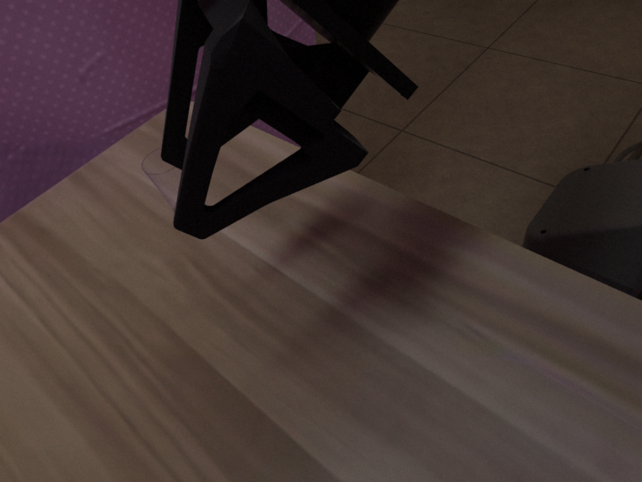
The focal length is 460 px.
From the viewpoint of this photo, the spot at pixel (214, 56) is 139 millimetres away.
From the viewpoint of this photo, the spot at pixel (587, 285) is 296 millimetres away.
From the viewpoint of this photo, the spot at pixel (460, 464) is 242 millimetres away.
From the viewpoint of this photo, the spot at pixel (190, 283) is 347 millimetres away.
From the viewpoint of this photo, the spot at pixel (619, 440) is 238 millimetres away.
